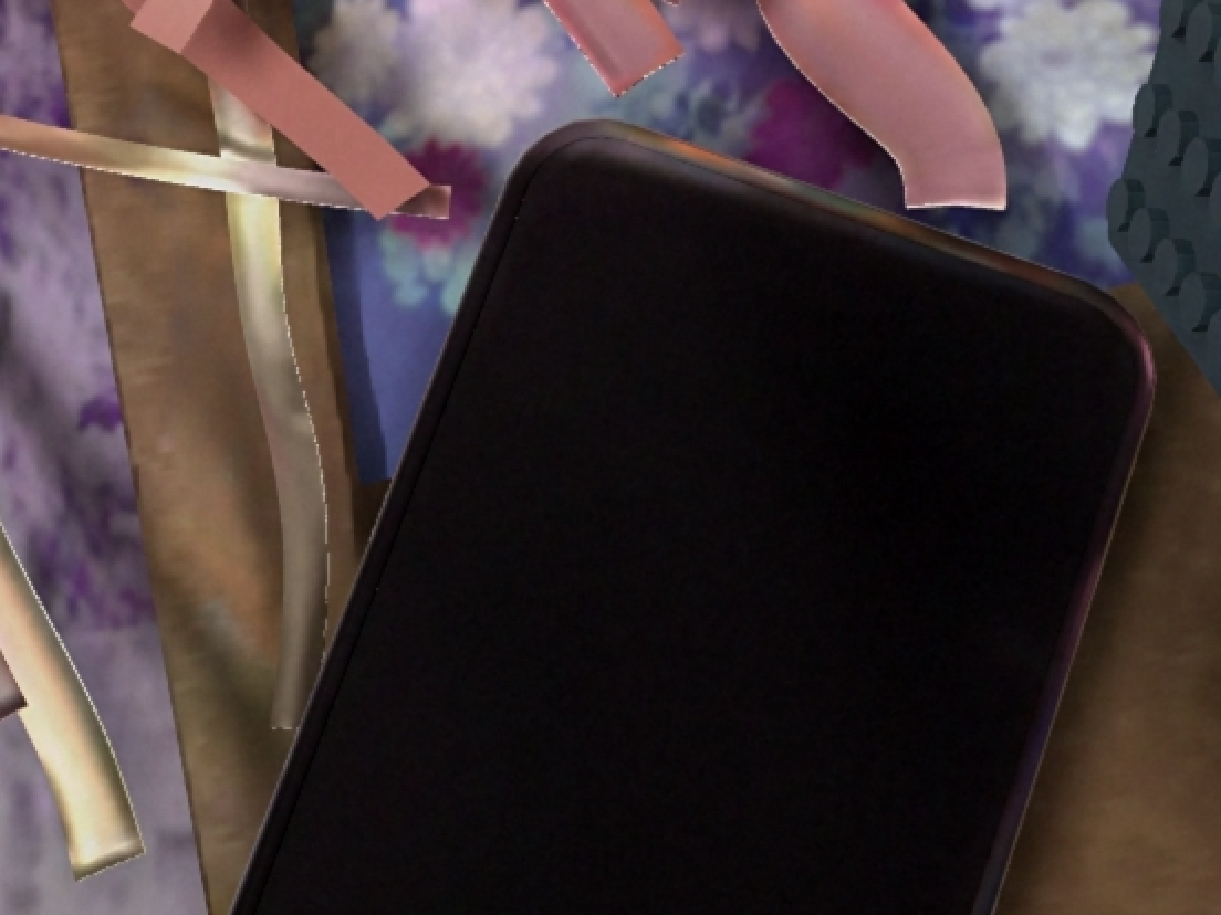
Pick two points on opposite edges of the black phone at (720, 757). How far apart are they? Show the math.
True size ≈ 8.0 cm
Edges: (338, 624), (1010, 858)
Apparent size = √((1010 - 338)² + (858 - 624)²) = 712 px
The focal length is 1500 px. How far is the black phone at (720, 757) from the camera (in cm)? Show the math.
Depth = focal length × true size / apparent size = 1500 × 8.0 / 712 = 16.9 cm
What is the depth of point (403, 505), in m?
0.173
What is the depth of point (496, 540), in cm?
17.3
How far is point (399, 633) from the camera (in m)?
0.172
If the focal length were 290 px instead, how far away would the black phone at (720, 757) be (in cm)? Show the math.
Depth = focal length × true size / apparent size = 290 × 8.0 / 712 = 3.3 cm
